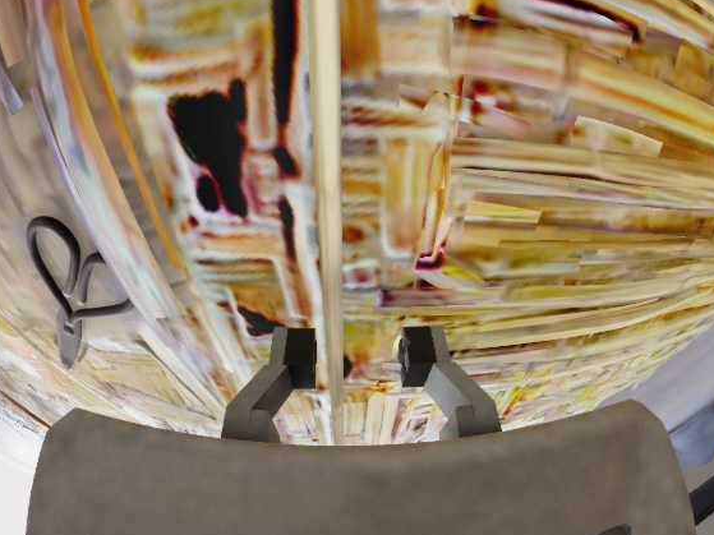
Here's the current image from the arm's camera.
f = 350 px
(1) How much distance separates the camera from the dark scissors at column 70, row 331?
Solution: around 17 centimetres
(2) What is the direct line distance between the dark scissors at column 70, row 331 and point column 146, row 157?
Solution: around 15 centimetres
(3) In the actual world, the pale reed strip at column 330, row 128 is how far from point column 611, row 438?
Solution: around 12 centimetres
